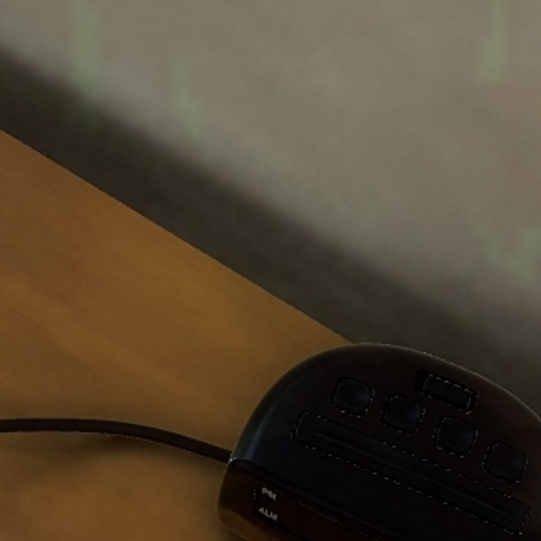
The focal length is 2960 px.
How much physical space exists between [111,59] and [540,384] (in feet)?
0.545

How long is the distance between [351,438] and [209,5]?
13.0 cm

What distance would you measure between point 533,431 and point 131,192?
19.5cm

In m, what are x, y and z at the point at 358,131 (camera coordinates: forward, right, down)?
(0.854, 0.025, -0.040)

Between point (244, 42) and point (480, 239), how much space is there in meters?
0.090

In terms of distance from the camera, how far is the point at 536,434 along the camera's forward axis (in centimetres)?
84.4

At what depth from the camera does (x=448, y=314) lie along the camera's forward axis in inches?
35.94

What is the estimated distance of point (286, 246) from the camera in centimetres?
94.2

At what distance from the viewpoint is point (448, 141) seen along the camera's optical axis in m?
0.827

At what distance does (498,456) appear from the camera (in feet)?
2.754

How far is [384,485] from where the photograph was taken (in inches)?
32.73

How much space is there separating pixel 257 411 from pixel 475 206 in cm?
8.6

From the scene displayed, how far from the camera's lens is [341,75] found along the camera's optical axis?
83.4 cm

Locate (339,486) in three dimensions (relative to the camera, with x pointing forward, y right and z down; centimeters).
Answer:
(83.1, 1.9, 6.1)

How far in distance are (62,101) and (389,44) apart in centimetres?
18.1

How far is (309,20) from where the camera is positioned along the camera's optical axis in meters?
0.820

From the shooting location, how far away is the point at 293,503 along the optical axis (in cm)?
83.9

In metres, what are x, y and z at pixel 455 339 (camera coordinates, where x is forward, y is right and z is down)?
(0.924, 0.058, 0.022)
